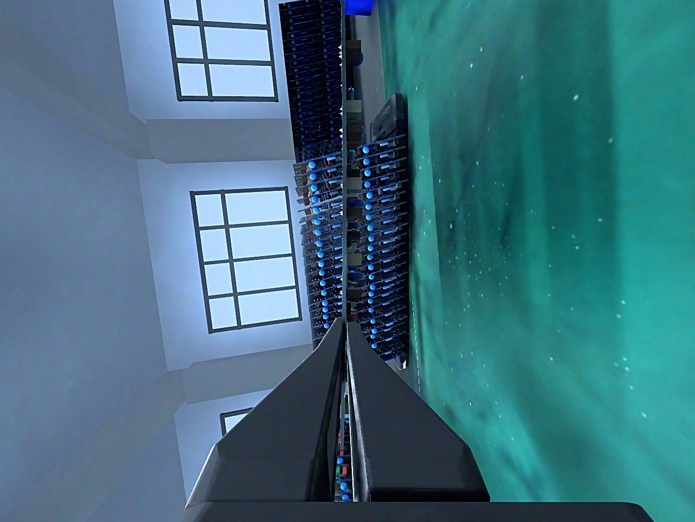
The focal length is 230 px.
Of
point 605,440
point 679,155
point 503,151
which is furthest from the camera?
point 503,151

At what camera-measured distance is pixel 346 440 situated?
418 mm

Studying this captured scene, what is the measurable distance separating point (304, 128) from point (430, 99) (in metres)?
0.422

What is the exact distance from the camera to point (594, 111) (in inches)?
5.35

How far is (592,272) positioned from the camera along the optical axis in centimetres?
14.5

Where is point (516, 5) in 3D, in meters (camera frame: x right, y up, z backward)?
(0.128, 0.194, -0.175)

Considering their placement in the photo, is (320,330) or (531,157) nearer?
(531,157)

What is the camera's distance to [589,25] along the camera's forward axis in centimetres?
13.4

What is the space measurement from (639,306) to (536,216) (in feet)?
0.260

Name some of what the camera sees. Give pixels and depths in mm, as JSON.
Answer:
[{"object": "circuit board panel", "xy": [349, 123], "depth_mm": 172}]

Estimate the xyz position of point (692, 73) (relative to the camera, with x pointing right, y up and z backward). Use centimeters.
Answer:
(15.2, 8.3, -10.2)

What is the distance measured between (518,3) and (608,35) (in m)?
0.084

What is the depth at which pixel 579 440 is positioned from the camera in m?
0.163

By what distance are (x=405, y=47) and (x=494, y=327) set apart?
405 mm

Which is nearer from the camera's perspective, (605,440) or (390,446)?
(390,446)

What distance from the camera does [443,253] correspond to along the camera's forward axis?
0.303m

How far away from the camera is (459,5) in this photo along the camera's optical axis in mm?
232

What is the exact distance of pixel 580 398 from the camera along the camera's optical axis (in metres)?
0.160
